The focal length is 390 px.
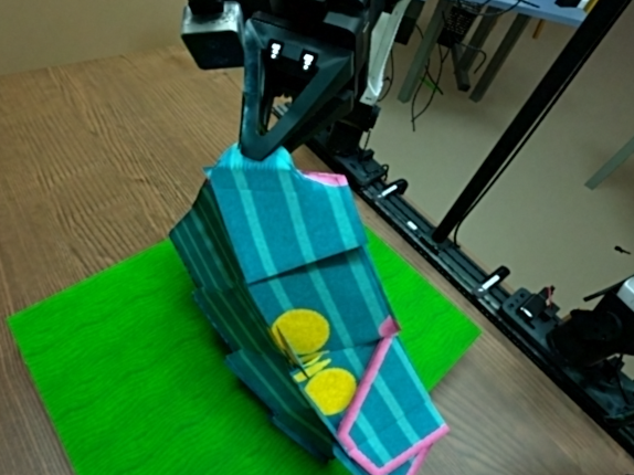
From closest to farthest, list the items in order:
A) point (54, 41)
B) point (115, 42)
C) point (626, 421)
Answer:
1. point (626, 421)
2. point (54, 41)
3. point (115, 42)

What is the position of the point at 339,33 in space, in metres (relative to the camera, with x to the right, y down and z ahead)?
(0.012, -0.110, 0.209)

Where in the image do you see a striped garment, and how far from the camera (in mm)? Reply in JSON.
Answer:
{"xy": [247, 268], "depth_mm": 248}

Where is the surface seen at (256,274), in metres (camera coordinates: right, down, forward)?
(-0.039, 0.023, 0.248)

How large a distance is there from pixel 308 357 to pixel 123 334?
0.270m

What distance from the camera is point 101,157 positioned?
0.690m

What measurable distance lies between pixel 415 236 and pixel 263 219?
52.7 cm

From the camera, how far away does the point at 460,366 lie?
23.75 inches

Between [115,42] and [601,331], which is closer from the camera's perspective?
[601,331]

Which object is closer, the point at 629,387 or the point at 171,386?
the point at 171,386

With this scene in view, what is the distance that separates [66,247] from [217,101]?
0.468 metres

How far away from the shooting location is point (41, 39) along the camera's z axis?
767 millimetres

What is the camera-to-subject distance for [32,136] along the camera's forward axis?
0.683m

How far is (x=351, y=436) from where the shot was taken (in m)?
0.301

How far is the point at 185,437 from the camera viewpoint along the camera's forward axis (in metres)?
0.397

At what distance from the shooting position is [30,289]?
51.7 cm

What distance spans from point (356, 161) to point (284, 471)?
1.791 ft

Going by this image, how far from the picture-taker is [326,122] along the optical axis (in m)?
0.253
